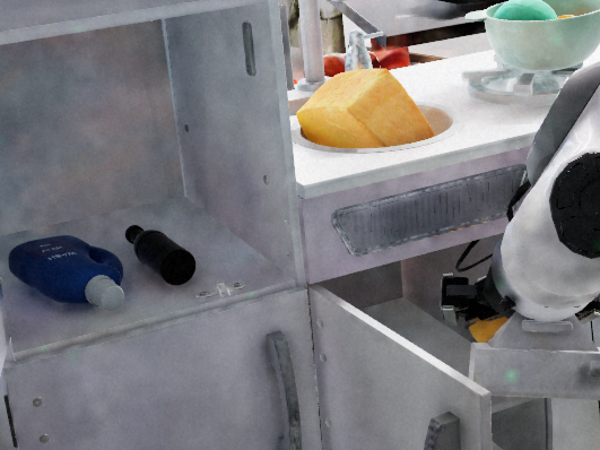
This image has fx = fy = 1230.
In the depth comparison of the open door near column 442, row 423 and the tap knob near column 356, row 44, the closer one is the open door.
The image puts the green bowl near column 513, row 37 at a depth of 1.16 m.
The range from the camera to the spot at column 253, row 283 is 1.04 m.
